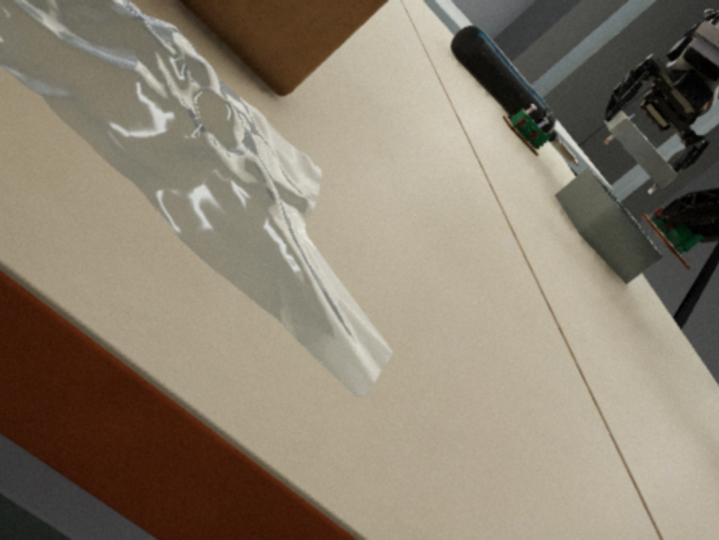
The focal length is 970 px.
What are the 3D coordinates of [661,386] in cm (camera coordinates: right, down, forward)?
(18.2, 7.0, 58.8)

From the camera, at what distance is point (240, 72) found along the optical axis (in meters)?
0.304

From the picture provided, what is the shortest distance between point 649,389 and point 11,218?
1.497 feet

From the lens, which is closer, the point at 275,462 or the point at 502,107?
the point at 275,462

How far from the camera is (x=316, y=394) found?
187mm

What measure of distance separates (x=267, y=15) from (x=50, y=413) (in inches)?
7.34

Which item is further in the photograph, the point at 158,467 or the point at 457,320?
the point at 457,320

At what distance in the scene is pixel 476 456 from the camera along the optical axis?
23.7 cm

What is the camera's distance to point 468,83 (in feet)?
3.193

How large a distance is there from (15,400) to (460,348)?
167mm

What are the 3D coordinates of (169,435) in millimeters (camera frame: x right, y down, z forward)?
(-29, 26, 150)

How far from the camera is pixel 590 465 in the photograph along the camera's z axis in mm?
320

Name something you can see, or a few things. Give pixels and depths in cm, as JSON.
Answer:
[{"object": "clear plastic bag", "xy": [208, 172], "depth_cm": 19.9}, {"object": "grey box", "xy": [596, 227], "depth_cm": 80.9}, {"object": "green electronic component", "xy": [537, 137], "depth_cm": 101.2}, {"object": "grey lid", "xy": [633, 135], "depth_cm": 91.2}]

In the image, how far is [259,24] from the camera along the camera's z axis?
0.996 ft

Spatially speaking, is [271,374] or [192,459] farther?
[271,374]

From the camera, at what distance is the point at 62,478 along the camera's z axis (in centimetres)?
20.3

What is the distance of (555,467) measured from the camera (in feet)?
0.935

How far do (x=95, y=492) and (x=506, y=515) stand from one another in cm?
10.7
